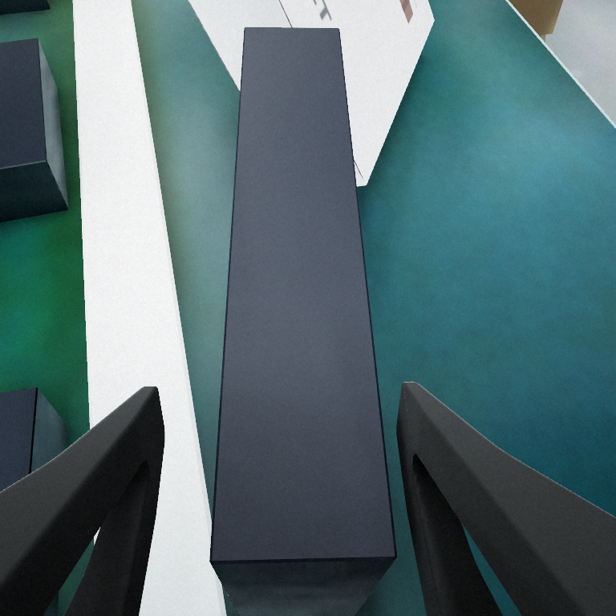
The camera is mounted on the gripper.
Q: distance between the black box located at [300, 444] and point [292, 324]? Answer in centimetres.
2.8 centimetres
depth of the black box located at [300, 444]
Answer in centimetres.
11.2 centimetres
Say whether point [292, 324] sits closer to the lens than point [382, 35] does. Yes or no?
yes
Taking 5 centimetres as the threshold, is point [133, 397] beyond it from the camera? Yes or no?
yes
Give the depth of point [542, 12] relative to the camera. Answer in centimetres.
97.5 centimetres
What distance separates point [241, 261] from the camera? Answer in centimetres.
13.7 centimetres
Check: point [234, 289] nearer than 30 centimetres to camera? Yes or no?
yes
